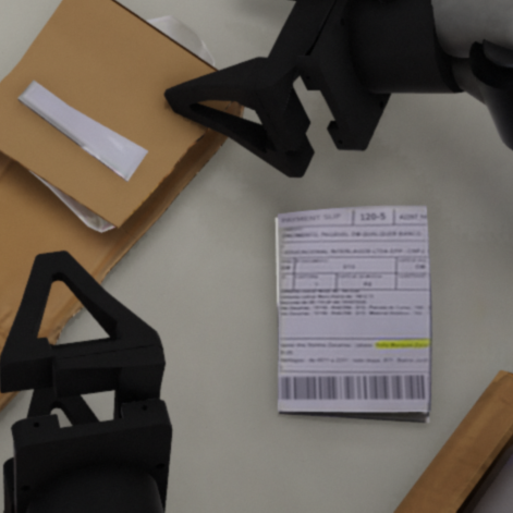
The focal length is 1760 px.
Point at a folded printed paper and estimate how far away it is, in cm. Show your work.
Position in the image: (343, 281)
Opposite edges: (352, 207), (355, 418)
Size in pixels = √((355 − 352)² + (418 − 207)²) = 211 px
Real size ≈ 10.9 cm
Depth = focal length × real size ÷ size in pixels = 1760 × 10.9 ÷ 211 = 90.9 cm
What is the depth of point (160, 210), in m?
0.931
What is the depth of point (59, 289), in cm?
91.1
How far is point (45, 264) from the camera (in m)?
0.775
